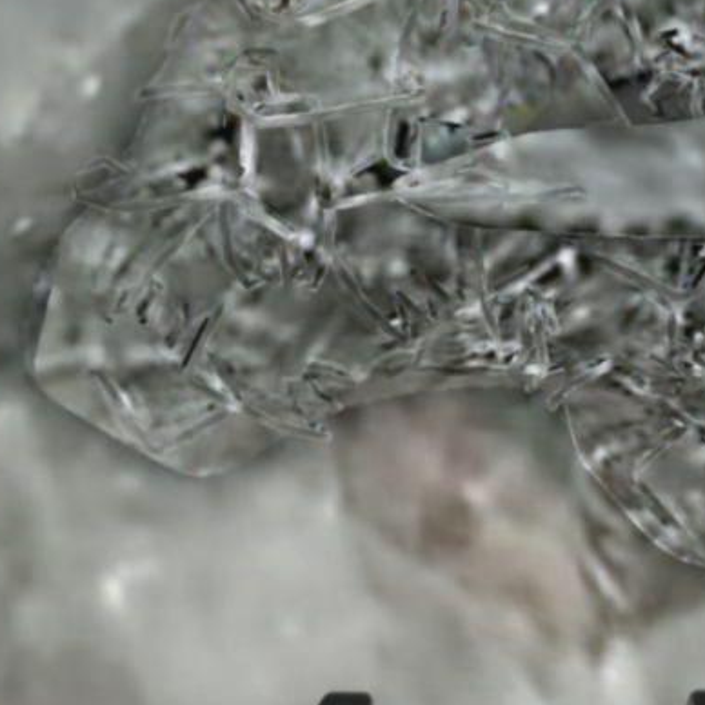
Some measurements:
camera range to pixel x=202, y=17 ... 14.7 cm
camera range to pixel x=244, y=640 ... 15.6 cm
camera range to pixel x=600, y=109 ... 15.1 cm
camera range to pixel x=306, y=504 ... 16.4 cm
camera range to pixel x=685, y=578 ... 17.0 cm
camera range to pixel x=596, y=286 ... 15.5 cm
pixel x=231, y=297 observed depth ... 15.1 cm
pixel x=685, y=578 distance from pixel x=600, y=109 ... 6.1 cm
